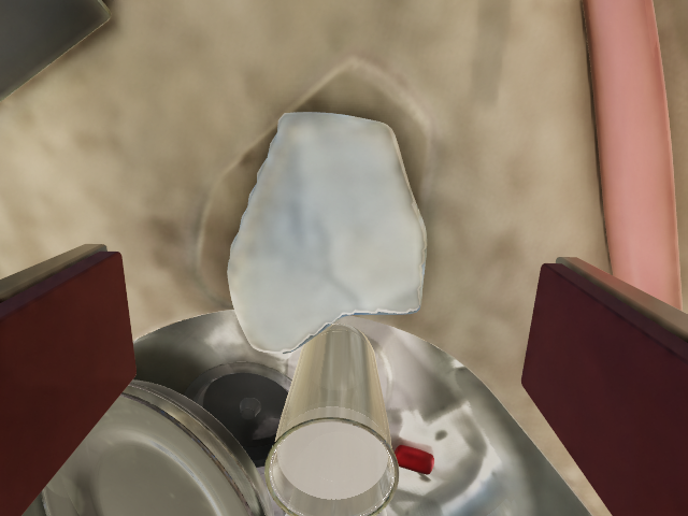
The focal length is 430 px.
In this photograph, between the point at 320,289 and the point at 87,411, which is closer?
the point at 87,411

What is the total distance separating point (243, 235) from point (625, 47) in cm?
10.0

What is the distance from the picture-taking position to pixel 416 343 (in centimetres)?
33.0

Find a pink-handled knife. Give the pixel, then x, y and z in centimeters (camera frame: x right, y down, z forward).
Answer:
(634, 129), at (6.9, -3.0, 10.2)

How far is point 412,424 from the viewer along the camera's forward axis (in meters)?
0.354

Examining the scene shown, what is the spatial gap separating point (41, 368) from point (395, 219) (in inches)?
3.29

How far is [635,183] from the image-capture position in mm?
106

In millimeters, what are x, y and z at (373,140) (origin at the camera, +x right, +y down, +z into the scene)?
(7, -29, 106)

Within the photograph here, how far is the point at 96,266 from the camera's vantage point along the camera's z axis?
0.063m

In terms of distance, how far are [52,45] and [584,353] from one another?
0.420 feet

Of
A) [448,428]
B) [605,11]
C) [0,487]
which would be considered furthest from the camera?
[448,428]

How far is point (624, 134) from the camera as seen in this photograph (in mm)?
103

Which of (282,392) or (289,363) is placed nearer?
(289,363)

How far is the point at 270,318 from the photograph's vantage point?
12.3 centimetres

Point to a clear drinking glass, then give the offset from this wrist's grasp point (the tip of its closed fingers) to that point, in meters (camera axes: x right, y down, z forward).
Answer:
(345, 439), offset (0.003, 0.085, 0.152)

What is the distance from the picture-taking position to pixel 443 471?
1.205 ft

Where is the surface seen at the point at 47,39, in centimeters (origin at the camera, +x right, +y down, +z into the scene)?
(-7.0, -5.2, 10.1)

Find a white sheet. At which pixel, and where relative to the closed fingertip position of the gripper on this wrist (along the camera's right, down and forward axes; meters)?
[342,227], offset (0.002, -0.019, 0.039)

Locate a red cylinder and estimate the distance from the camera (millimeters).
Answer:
(410, 462), 353 millimeters

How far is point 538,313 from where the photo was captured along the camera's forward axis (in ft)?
0.236

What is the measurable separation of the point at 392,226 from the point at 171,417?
0.214 metres
